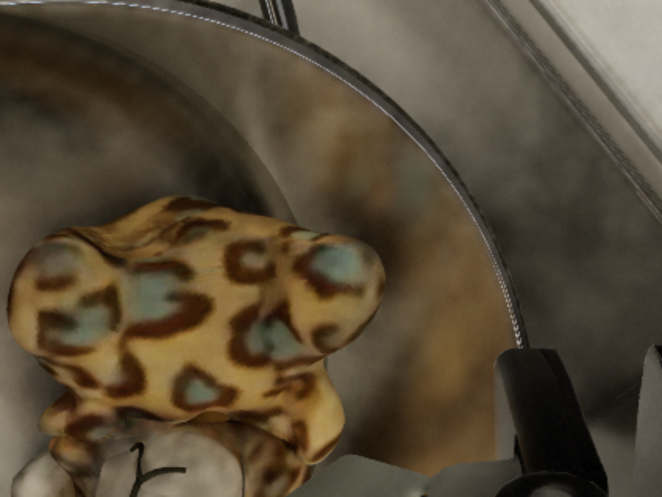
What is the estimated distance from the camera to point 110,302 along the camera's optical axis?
0.177 meters

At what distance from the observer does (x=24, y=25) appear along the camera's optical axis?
0.182 m

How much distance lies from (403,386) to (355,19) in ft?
0.183

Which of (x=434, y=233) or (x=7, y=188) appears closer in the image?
(x=434, y=233)

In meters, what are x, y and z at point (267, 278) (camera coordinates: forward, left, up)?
(0.181, 0.009, -0.004)

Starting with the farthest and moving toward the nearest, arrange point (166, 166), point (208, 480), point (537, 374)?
point (166, 166) → point (208, 480) → point (537, 374)

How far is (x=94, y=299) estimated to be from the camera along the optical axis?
17.5cm

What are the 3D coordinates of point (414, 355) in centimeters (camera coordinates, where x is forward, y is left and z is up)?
(18.9, -1.2, -1.5)

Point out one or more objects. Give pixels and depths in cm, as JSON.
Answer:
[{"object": "leopard print doll", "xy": [209, 328], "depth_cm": 18.0}]

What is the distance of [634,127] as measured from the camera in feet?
0.428

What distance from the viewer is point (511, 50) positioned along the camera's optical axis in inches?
7.79

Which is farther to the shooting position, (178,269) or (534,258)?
(534,258)

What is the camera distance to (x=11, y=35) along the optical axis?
0.183 metres

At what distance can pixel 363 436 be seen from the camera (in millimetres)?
203

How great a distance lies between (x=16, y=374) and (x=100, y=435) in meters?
0.020

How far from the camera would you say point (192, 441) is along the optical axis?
0.182m

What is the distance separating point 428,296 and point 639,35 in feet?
0.203

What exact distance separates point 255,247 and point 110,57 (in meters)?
0.035
